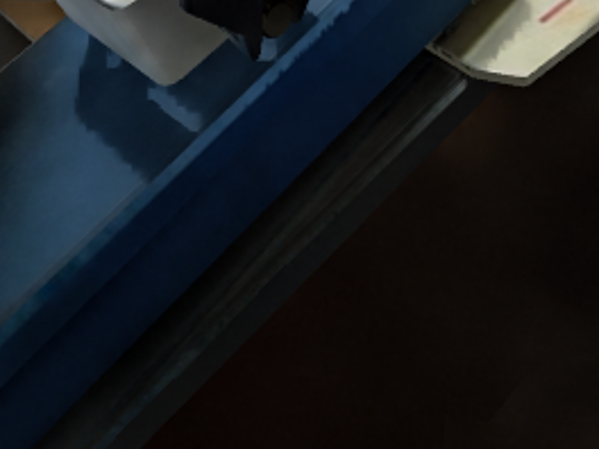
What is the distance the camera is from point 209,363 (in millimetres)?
331

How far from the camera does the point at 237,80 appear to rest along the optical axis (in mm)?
276

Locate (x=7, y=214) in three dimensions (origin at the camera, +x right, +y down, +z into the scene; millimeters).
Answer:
(-93, -5, 277)

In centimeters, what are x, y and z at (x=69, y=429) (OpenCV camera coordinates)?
(-8.1, 7.2, 31.5)

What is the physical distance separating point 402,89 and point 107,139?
13.0cm

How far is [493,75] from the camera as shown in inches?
12.96

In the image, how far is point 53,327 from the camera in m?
0.28

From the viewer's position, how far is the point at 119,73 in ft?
0.96

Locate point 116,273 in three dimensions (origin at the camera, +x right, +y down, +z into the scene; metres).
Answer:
(-0.060, 0.015, 0.286)

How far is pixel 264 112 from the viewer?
286mm

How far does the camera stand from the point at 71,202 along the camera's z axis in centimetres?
27.2

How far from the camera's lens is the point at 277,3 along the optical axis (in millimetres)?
230

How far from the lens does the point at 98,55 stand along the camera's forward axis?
300 millimetres
